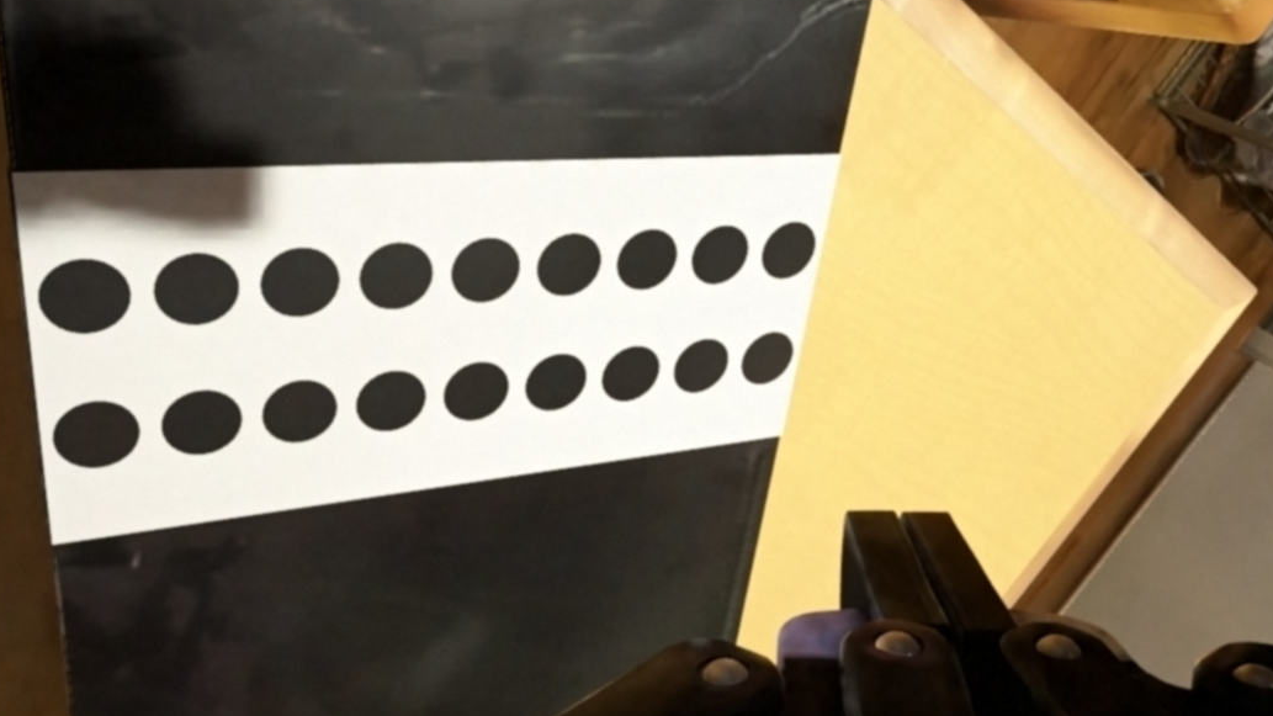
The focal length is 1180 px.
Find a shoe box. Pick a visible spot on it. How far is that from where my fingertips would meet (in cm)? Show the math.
Where the fingertips would meet: pixel (894, 576), depth ≈ 16.9 cm
Shoe box: pixel (462, 328), depth ≈ 33.1 cm
Forward = object depth − fingertip depth = 33.1 − 16.9 = 16.2 cm
Right of the fingertips ≈ -9.1 cm
Down from the fingertips ≈ -3.4 cm
Total distance = √(forward² + right² + down²) = √(16.2² + (-9.1)² + (-3.4)²) = 18.9 cm
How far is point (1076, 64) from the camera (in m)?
1.636
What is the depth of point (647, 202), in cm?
34.0
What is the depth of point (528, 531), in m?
0.376
